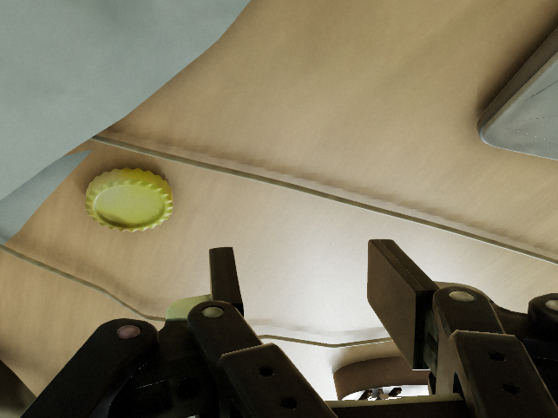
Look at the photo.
* **finger alignment to the yellow disc at x=139, y=200:** 0.05 meters to the left, 0.01 meters up
* **the wire hanger at x=337, y=199 offset from fingertips:** 0.02 meters to the right, 0.01 meters up, 0.04 meters forward
* **range to the point at x=490, y=260 from gripper tips:** 0.14 meters
* **fingers-to-point at x=135, y=188 vertical offset, tool frame:** 0.02 meters up
* **the yellow disc at x=139, y=200 distance along gripper axis:** 0.03 meters
